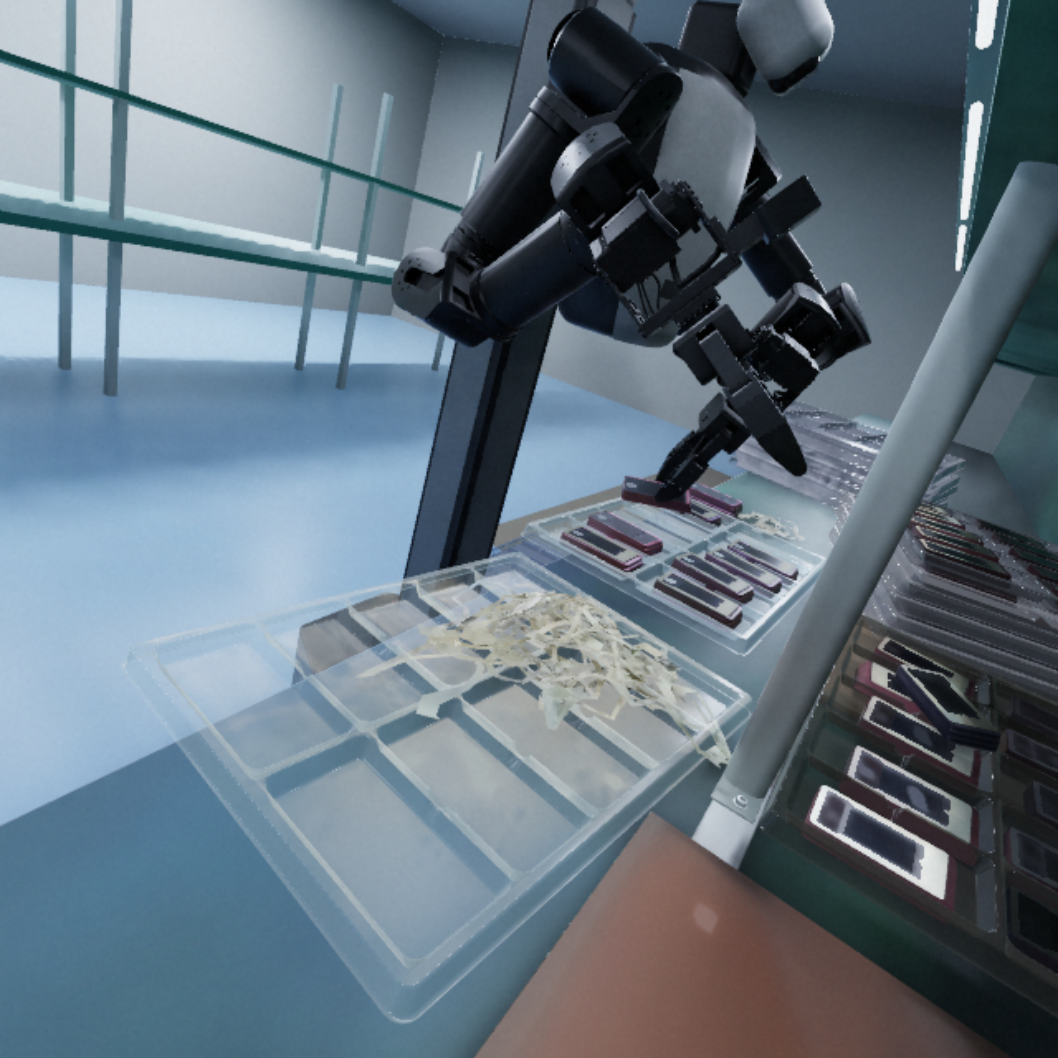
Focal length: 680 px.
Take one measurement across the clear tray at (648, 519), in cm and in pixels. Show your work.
Actual size ~ 32.3 cm
Edges: (584, 507), (790, 610)
Size in the image = sqrt((790 - 584)**2 + (610 - 507)**2) = 230 px
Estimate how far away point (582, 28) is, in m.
0.723
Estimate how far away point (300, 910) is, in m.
0.357
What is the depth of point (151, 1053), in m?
0.283
